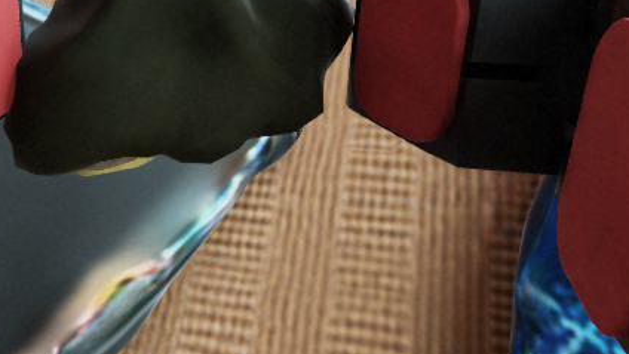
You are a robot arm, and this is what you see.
Prompt: Next, the distance between the surface at <54, 282> and the surface at <471, 110>. Use inches. Format: JSON
Response: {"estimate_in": 7}

Prompt: whats closer to the camera the surface at <211, 211> or the surface at <174, 92>
Format: JSON
Response: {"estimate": "surface at <174, 92>"}

Prompt: Need depth of the surface at <54, 282> from the camera. Use inches. Format: JSON
Response: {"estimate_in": 10}

Prompt: Is the distance from the camera to the surface at <244, 147> smaller than the distance from the camera to the surface at <471, 110>? Format: JSON
Response: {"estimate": false}

Prompt: is the surface at <157, 225> further away than 6 inches from cam
Format: JSON
Response: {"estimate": true}

Prompt: Taking depth into account, what's the distance between the surface at <211, 211> and the surface at <157, 225> (inches)? Format: JSON
Response: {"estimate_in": 1}

Prompt: How far away from the viewer does the surface at <423, 21> sit (inches)? Format: JSON
Response: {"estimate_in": 5}

